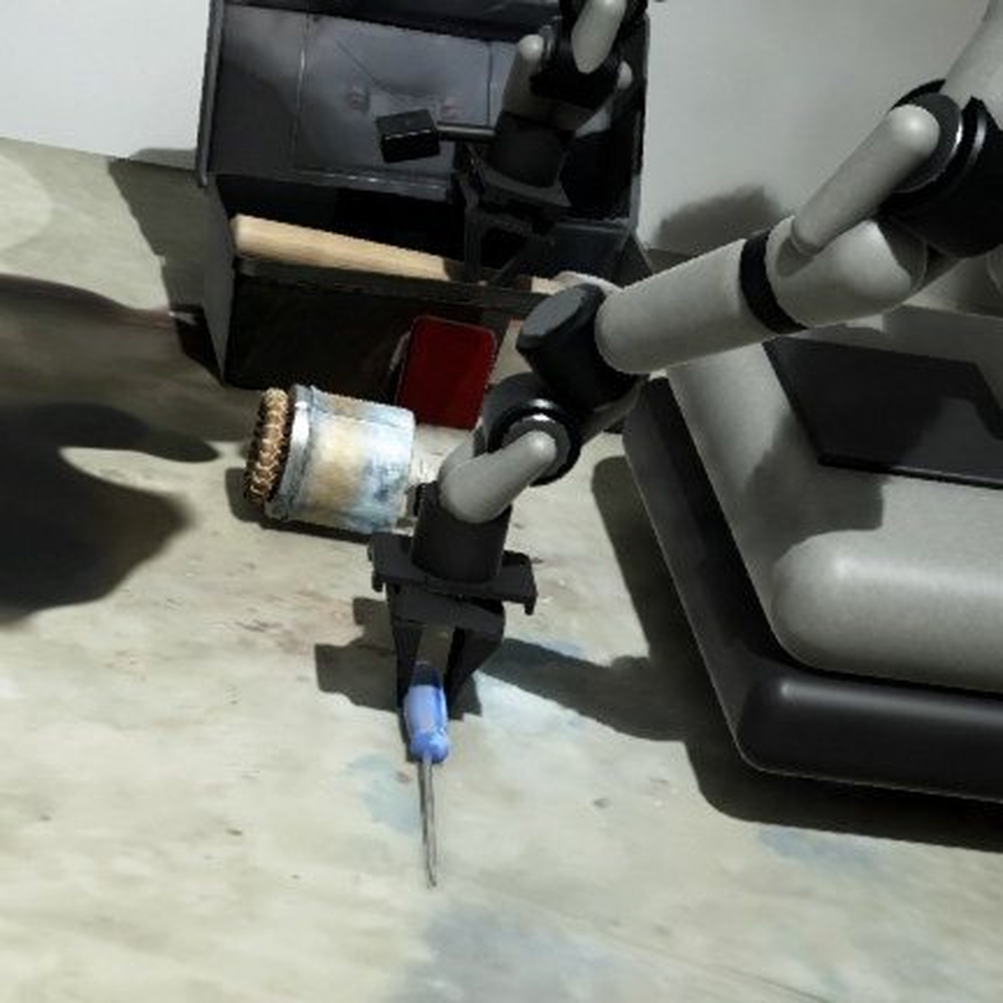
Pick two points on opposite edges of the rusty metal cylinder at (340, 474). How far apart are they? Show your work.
Real size ≈ 8.7 cm
Endpoints: (331, 526), (354, 399)
Apparent size = √((354 - 331)² + (526 - 399)²) = 129 px
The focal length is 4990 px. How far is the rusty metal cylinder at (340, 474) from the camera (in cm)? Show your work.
Distance = focal length · real size / apparent size = 4990 · 8.7 / 129 = 336.5 cm
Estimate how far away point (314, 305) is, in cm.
354.2
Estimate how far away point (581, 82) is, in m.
3.537
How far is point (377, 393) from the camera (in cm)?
358.2
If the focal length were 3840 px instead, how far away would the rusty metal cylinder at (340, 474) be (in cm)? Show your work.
Distance = focal length · real size / apparent size = 3840 · 8.7 / 129 = 259.0 cm
